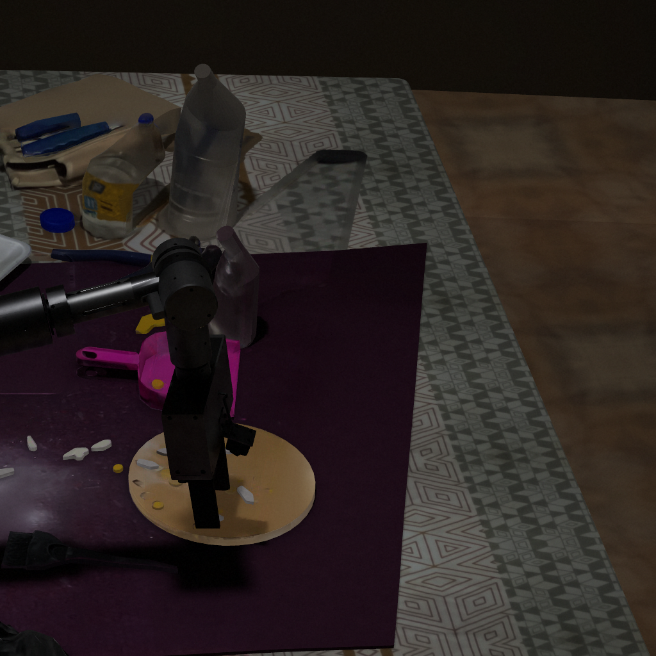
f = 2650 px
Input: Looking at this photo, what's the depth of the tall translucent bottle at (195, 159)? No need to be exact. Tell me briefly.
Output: Roughly 3.3 meters.
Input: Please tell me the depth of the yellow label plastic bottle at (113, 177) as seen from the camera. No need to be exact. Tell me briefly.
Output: Depth: 3.3 meters.
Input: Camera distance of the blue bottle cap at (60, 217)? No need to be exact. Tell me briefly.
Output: It's roughly 3.4 meters from the lens.
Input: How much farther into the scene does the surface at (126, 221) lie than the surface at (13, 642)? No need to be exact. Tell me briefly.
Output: Depth difference is 0.7 meters.
